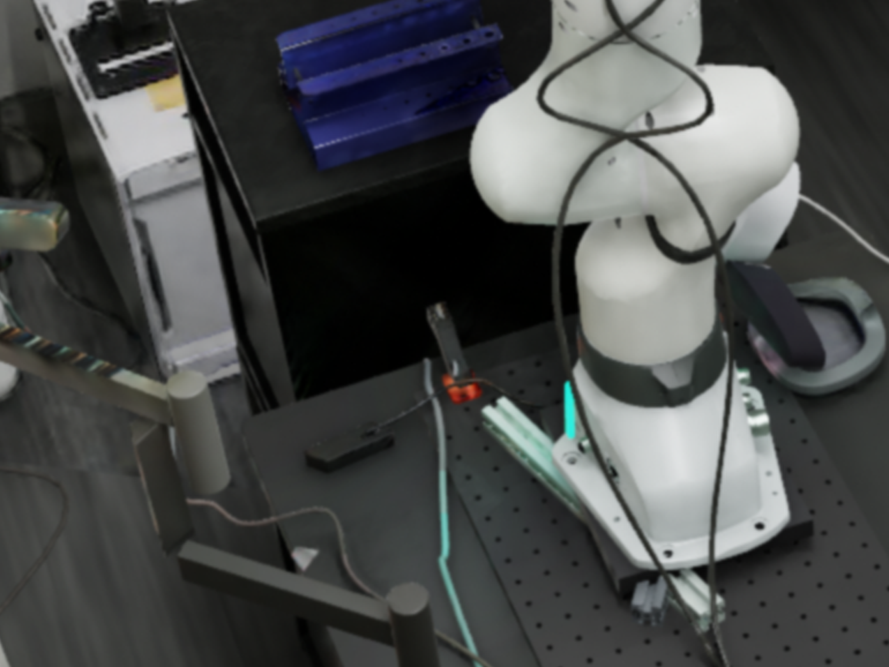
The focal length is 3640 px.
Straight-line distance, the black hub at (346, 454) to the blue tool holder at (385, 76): 37 cm.
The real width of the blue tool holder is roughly 13 cm.
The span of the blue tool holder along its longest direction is 21 cm.
